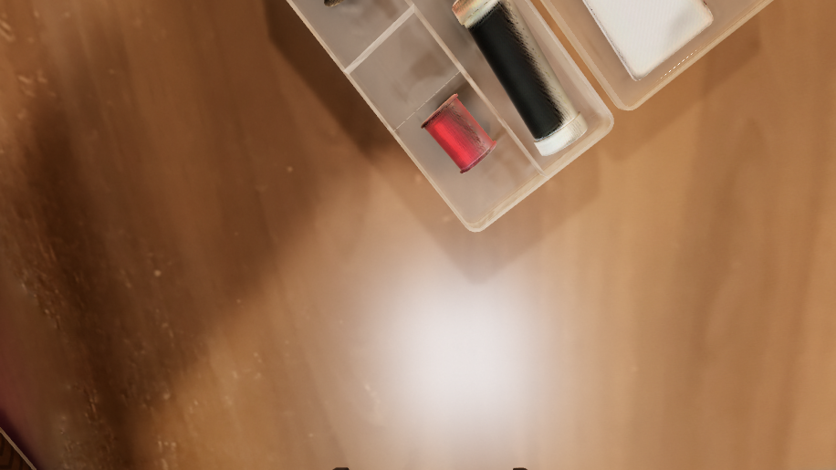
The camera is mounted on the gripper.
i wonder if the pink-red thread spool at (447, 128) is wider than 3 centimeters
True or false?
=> False.
